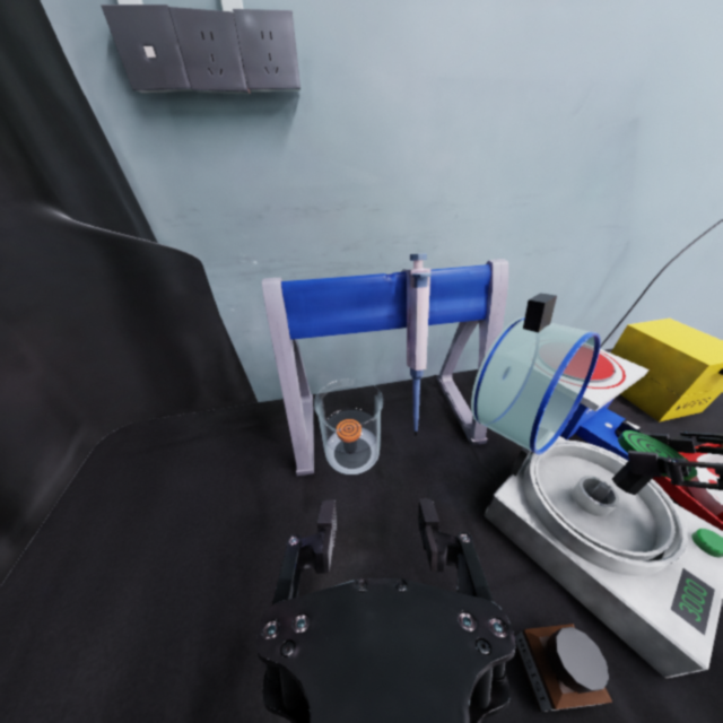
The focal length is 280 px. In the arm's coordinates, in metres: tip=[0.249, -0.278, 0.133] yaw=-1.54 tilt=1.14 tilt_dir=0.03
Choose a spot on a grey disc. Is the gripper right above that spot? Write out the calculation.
Grey disc: pixel (585, 661)
Spot straight below the gripper: (375, 613)
Offset right in the picture ≈ 0.161 m
Offset up in the picture ≈ -0.044 m
Picture right, in the arm's axes = (cos(yaw), sin(yaw)) = (cos(-1.54), sin(-1.54)) = (0.031, -1.000)
Picture up, in the arm's axes = (-sin(yaw), cos(yaw)) = (1.000, 0.031)
Move = offset right × picture right + offset up × picture up = 0.161 × (0.031, -1.000) + (-0.044) × (1.000, 0.031) = (-0.039, -0.162) m
Target = tip + move = (0.249, -0.278) + (-0.039, -0.162) = (0.210, -0.440) m
Distance to move = √((-0.039)² + (-0.162)²) = 0.167 m
Lined up (within 0.02 m)? 0.167 ≥ 0.02, so no
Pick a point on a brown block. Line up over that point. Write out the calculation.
Brown block: pixel (552, 687)
Spot straight below the gripper: (375, 613)
Offset right in the picture ≈ 0.140 m
Offset up in the picture ≈ -0.055 m
Picture right, in the arm's axes = (cos(yaw), sin(yaw)) = (cos(-1.54), sin(-1.54)) = (0.031, -1.000)
Picture up, in the arm's axes = (-sin(yaw), cos(yaw)) = (1.000, 0.031)
Move = offset right × picture right + offset up × picture up = 0.140 × (0.031, -1.000) + (-0.055) × (1.000, 0.031) = (-0.051, -0.142) m
Target = tip + move = (0.249, -0.278) + (-0.051, -0.142) = (0.198, -0.420) m
Distance to move = √((-0.051)² + (-0.142)²) = 0.151 m
Already lined up (within 0.02 m)? 0.151 ≥ 0.02, so no
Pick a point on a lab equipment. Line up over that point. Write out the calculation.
Lab equipment: pixel (530, 408)
Spot straight below the gripper: (375, 613)
Offset right in the picture ≈ 0.149 m
Offset up in the picture ≈ 0.105 m
Picture right, in the arm's axes = (cos(yaw), sin(yaw)) = (cos(-1.54), sin(-1.54)) = (0.031, -1.000)
Picture up, in the arm's axes = (-sin(yaw), cos(yaw)) = (1.000, 0.031)
Move = offset right × picture right + offset up × picture up = 0.149 × (0.031, -1.000) + 0.105 × (1.000, 0.031) = (0.110, -0.146) m
Target = tip + move = (0.249, -0.278) + (0.110, -0.146) = (0.359, -0.424) m
Distance to move = √(0.110² + (-0.146)²) = 0.183 m
Already lined up (within 0.02 m)? 0.183 ≥ 0.02, so no
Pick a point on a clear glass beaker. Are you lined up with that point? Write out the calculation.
Clear glass beaker: pixel (354, 417)
Spot straight below the gripper: (375, 613)
Offset right in the picture ≈ -0.023 m
Offset up in the picture ≈ 0.222 m
Picture right, in the arm's axes = (cos(yaw), sin(yaw)) = (cos(-1.54), sin(-1.54)) = (0.031, -1.000)
Picture up, in the arm's axes = (-sin(yaw), cos(yaw)) = (1.000, 0.031)
Move = offset right × picture right + offset up × picture up = -0.023 × (0.031, -1.000) + 0.222 × (1.000, 0.031) = (0.221, 0.030) m
Target = tip + move = (0.249, -0.278) + (0.221, 0.030) = (0.470, -0.248) m
Distance to move = √(0.221² + 0.030²) = 0.223 m
Lined up (within 0.02 m)? 0.223 ≥ 0.02, so no
